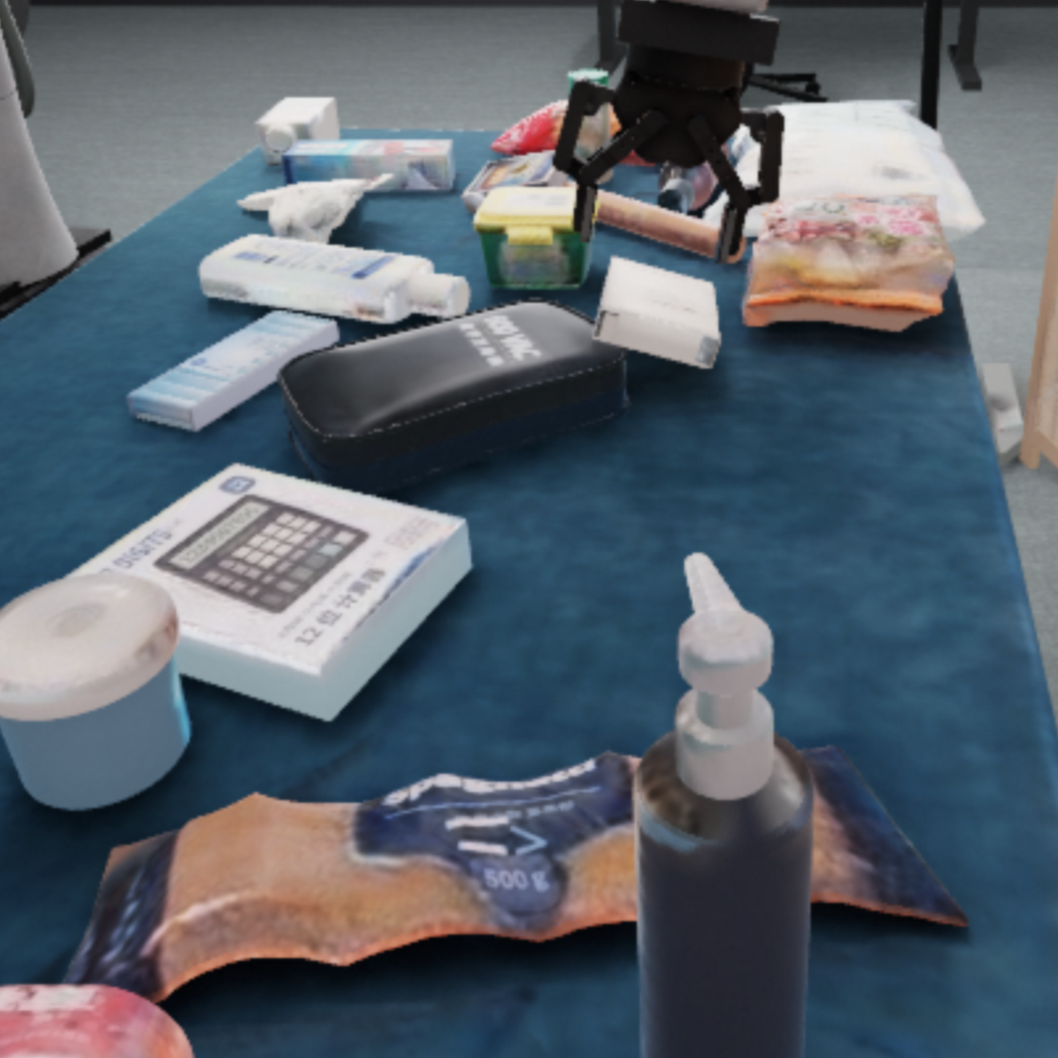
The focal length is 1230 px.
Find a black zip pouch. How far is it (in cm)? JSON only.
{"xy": [443, 398], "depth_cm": 69.6}
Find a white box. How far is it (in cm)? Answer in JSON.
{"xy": [656, 319], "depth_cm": 74.9}
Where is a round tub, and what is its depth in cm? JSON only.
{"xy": [53, 759], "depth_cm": 46.4}
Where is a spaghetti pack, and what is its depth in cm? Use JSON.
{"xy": [298, 896], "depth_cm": 41.4}
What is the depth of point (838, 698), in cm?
52.6
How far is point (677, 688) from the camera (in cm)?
53.5
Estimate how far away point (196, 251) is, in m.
1.041
